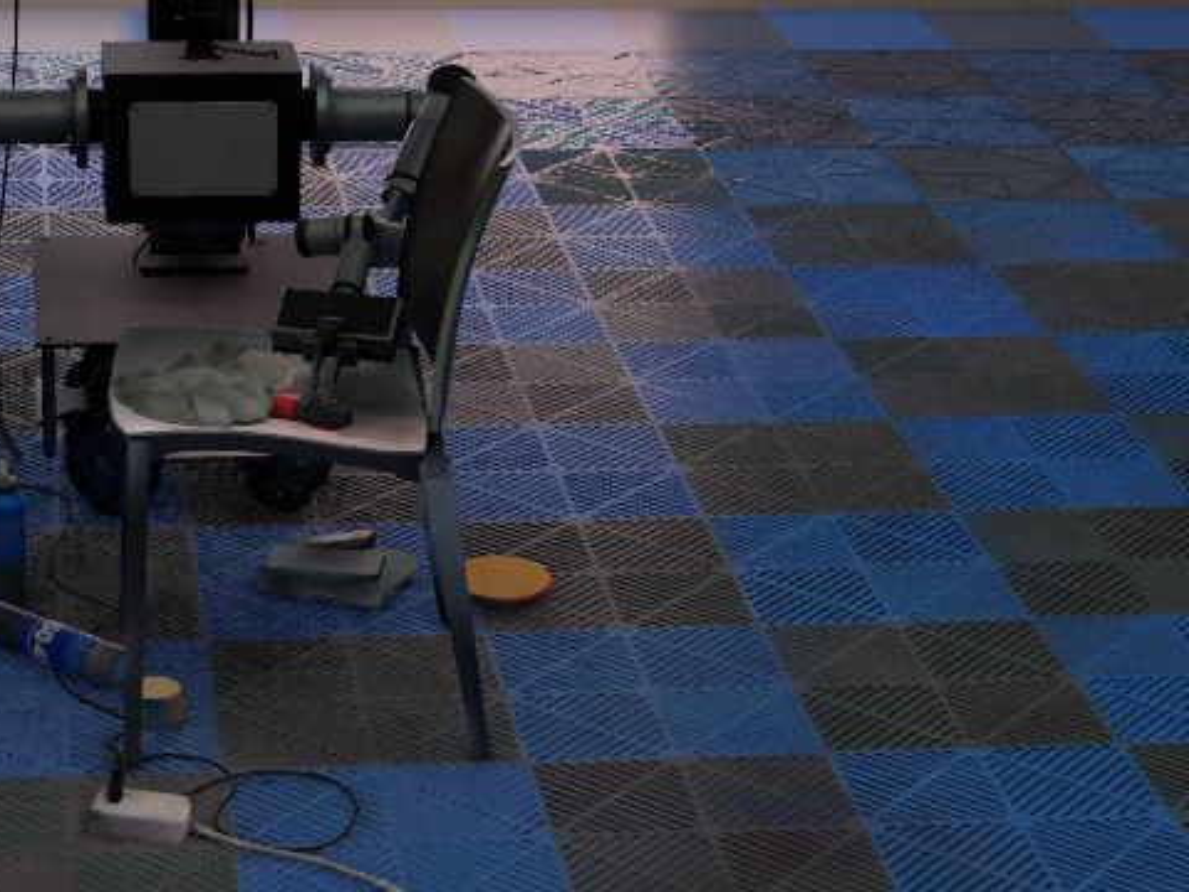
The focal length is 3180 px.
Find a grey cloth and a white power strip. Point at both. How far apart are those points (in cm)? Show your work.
Grey cloth: pixel (224, 370), depth ≈ 409.5 cm
White power strip: pixel (117, 821), depth ≈ 392.1 cm
Gap in the image plane ≈ 57.4 cm
Depth gap = 409.5 - 392.1 = 17.4 cm
Straight-line distance = sqrt(gap in the image plane^2 + depth gap^2) = sqrt(57.4^2 + 17.4^2) = 60.0 cm
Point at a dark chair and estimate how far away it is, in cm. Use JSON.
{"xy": [432, 266], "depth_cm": 423.3}
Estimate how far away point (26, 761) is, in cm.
411.3
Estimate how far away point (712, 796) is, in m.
4.071
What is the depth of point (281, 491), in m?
4.987
